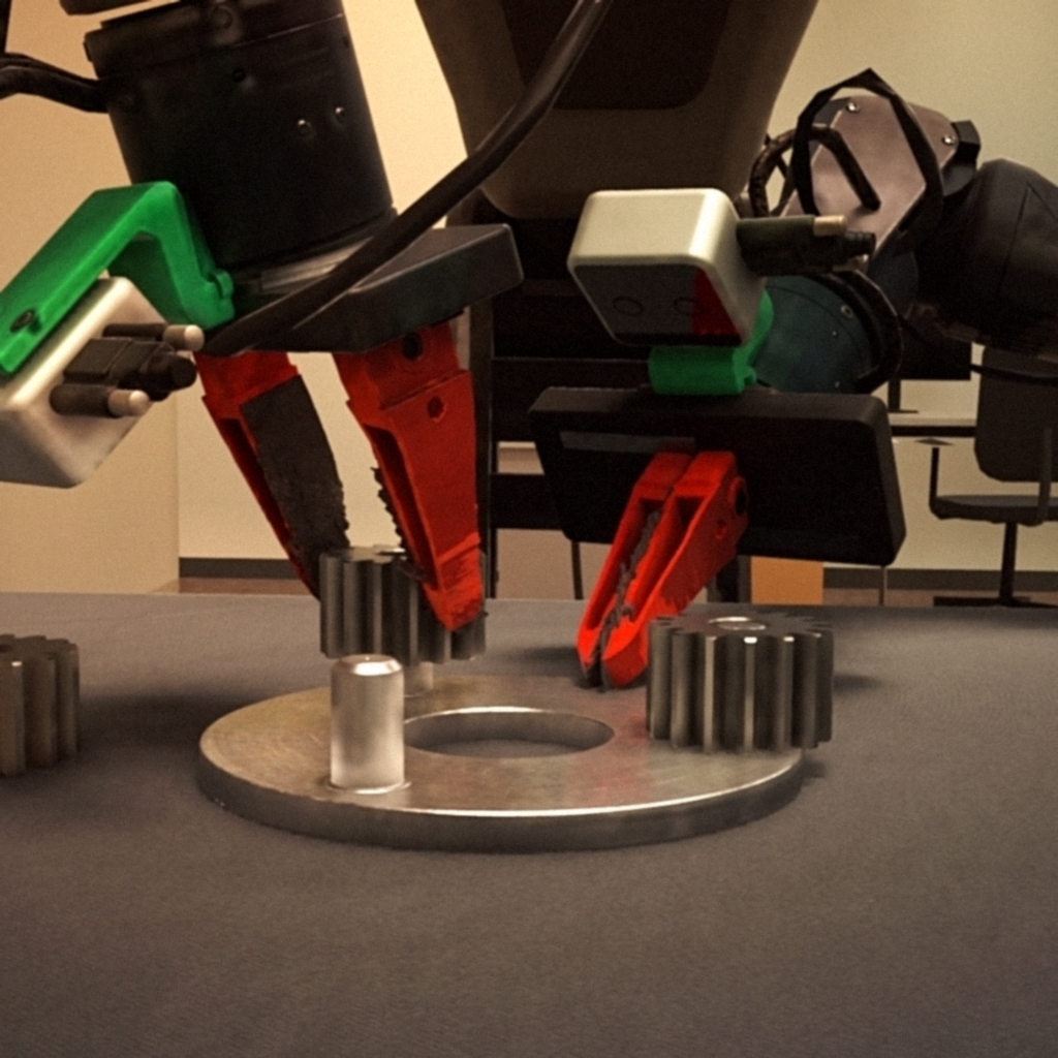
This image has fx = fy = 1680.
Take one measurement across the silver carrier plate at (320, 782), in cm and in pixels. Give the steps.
True size ≈ 13.4 cm
Edge pixels: (205, 731), (794, 795)
Size in the image = √((794 - 205)² + (795 - 731)²) = 592 px
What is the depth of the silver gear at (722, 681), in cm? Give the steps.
True size ≈ 4.2 cm
Edge pixels: (646, 680), (832, 683)
Size in the image = √((832 - 646)² + (683 - 680)²) = 186 px
Distance = focal length × true size / size in the image = 1680 × 4.2 / 186 = 37.9 cm
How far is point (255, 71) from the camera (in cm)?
35.8
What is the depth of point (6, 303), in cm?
35.6
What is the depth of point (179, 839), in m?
0.328
